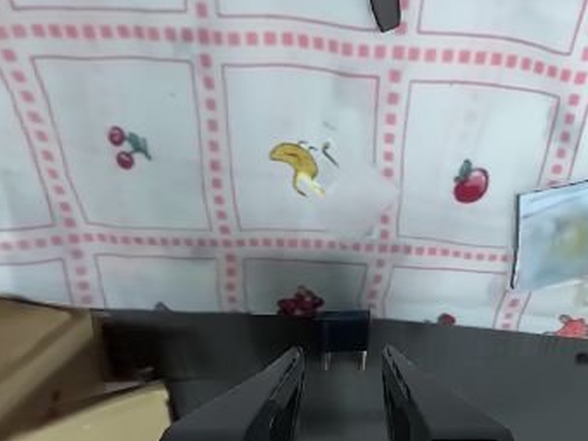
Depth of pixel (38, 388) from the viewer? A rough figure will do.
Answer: about 7 inches
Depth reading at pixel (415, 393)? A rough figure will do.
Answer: about 4 inches
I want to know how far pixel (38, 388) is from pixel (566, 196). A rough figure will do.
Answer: about 10 inches
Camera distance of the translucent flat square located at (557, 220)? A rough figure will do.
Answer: about 5 inches
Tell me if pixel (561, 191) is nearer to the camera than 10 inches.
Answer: yes
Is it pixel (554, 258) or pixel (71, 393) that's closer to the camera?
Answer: pixel (554, 258)
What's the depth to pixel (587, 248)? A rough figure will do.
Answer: about 5 inches
